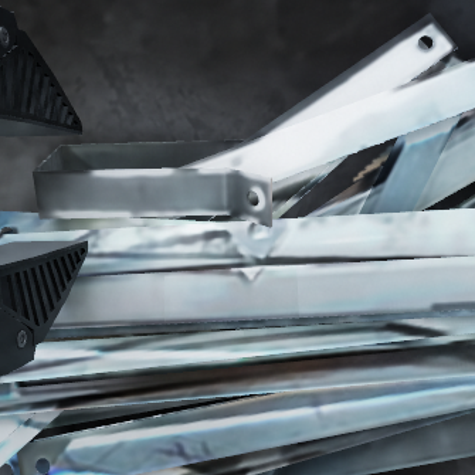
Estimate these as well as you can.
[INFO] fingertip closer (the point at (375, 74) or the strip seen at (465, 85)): The point at (375, 74).
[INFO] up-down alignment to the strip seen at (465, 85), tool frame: Up by 3.9 centimetres.
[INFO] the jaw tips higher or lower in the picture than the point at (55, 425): Higher.
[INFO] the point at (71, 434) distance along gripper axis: 0.8 centimetres.
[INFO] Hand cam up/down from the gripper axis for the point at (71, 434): Down.
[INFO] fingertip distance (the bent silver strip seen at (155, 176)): 3.7 centimetres.
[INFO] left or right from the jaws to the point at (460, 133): Right.
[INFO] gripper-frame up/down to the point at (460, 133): Up by 2.1 centimetres.
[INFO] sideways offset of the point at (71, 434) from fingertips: Right by 0.2 centimetres.
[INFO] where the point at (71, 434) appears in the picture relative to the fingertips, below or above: Below.
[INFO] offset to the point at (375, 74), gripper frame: Right by 11.8 centimetres, up by 4.5 centimetres and forward by 3.5 centimetres.
